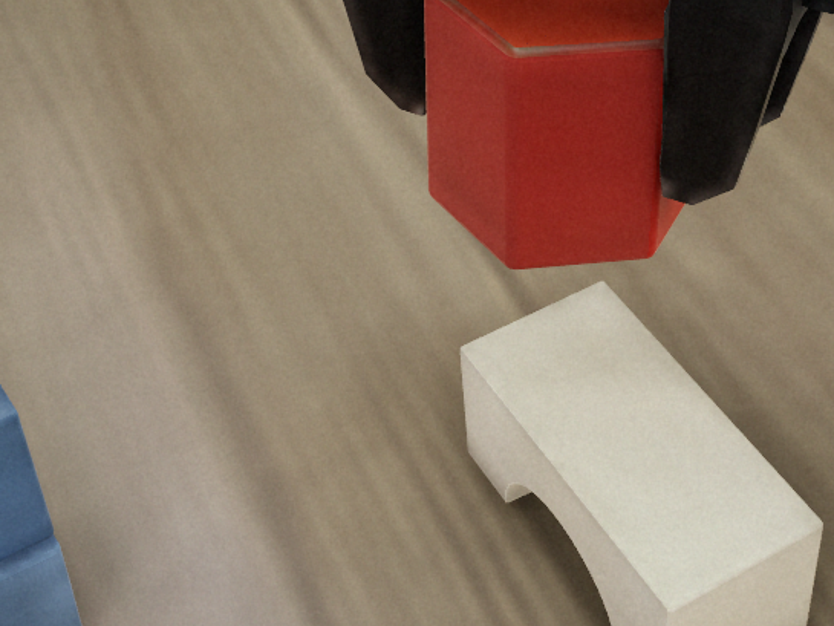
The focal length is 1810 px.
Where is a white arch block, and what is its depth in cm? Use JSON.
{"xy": [692, 499], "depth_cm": 27.5}
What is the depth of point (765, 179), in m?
0.369
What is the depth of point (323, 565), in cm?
30.2
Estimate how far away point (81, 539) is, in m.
0.307
